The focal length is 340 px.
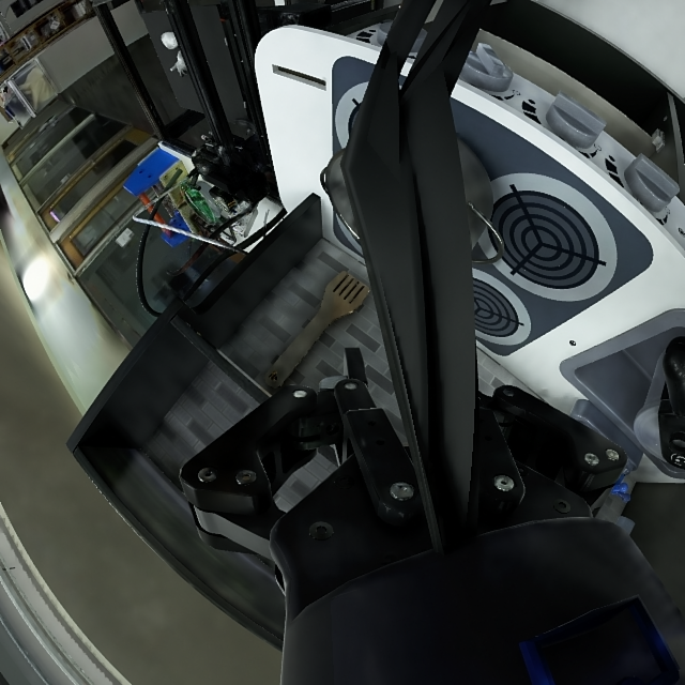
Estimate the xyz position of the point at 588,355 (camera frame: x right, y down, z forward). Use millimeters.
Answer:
(228, 12, 264)

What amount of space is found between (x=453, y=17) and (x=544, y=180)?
0.646 feet

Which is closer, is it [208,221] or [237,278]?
[237,278]

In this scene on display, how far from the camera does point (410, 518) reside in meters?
0.07

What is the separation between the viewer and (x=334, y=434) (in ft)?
0.40

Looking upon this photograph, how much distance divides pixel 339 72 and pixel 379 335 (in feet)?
0.94

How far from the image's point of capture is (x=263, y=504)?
0.07m

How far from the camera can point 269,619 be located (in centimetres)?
22.5

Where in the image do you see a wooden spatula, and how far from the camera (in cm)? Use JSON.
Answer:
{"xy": [331, 298], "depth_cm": 40.7}

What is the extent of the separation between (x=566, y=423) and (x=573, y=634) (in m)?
0.10

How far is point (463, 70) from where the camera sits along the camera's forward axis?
176 millimetres

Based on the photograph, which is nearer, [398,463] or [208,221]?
[398,463]

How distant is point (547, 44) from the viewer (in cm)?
33.1

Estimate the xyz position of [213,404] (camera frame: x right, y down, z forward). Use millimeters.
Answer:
(-152, 72, 382)

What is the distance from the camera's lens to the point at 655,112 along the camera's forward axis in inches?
10.83

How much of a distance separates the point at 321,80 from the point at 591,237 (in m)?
0.23

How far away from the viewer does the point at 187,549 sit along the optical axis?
0.811 ft

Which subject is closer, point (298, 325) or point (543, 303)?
point (543, 303)
